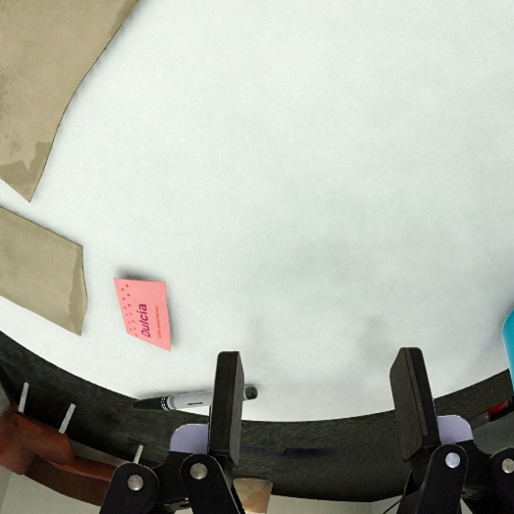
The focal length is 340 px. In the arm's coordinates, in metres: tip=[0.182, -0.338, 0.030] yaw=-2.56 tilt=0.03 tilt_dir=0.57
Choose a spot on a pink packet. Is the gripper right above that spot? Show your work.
Pink packet: pixel (149, 303)
Going straight down, the gripper lands at: (315, 264)
Gap right in the picture ≈ -0.091 m
Gap up in the picture ≈ -0.029 m
Picture right, in the arm's axes = (cos(yaw), sin(yaw)) = (cos(-2.56), sin(-2.56)) = (-0.836, -0.549)
Picture up, in the arm's axes = (-sin(yaw), cos(yaw)) = (0.549, -0.836)
Move = gap right * picture right + gap up * picture up = -0.091 * (-0.836, -0.549) + (-0.029) * (0.549, -0.836) = (0.060, 0.074) m
New position = tip + move = (0.182, -0.338) + (0.060, 0.074) = (0.242, -0.264) m
Length of the move = sqrt(0.060^2 + 0.074^2) = 0.095 m
Lined up (within 0.02 m)? 0.095 >= 0.02, so no
